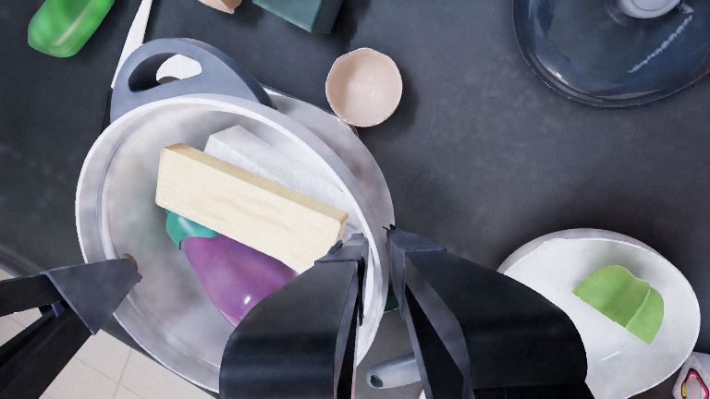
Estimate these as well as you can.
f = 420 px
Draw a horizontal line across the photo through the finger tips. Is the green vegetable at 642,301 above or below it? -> below
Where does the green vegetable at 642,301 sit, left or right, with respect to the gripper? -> right
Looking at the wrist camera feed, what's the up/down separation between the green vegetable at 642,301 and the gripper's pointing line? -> 7.6cm down
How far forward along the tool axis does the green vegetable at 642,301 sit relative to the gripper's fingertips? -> 4.8cm
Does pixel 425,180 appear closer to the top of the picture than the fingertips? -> yes
